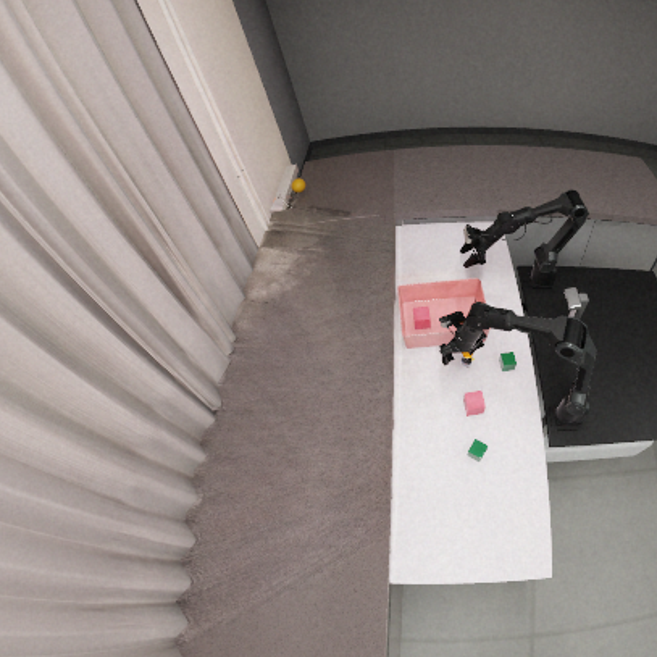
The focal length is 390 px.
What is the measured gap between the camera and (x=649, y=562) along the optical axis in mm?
1187

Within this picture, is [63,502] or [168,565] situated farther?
[168,565]

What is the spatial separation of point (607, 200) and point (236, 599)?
88.81 inches

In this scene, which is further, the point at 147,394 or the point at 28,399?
the point at 147,394

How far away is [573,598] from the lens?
48.69 inches

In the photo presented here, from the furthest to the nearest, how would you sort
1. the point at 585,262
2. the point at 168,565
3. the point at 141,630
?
the point at 585,262 → the point at 168,565 → the point at 141,630

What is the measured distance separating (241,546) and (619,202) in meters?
2.173

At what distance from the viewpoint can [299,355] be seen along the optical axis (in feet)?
4.517

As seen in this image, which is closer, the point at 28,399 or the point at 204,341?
the point at 28,399

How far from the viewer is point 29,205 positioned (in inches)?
24.53

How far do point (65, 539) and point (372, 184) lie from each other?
187.9 centimetres

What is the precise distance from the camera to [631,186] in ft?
4.943

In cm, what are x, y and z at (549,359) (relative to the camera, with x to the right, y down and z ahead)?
(78.9, 8.9, 122.8)

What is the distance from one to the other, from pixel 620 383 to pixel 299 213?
5.208ft

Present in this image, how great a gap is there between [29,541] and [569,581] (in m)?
2.078

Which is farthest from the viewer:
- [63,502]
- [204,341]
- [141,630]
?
[204,341]

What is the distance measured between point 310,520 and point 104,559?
0.605 metres

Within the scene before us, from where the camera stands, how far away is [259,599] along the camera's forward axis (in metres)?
0.931

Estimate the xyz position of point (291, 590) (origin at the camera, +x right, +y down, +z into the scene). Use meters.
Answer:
(-0.125, 0.740, 0.929)

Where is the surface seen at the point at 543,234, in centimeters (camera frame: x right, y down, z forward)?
(102.5, -49.5, 166.3)

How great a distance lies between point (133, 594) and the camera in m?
0.793

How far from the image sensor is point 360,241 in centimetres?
163.5

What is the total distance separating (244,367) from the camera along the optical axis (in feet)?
4.641
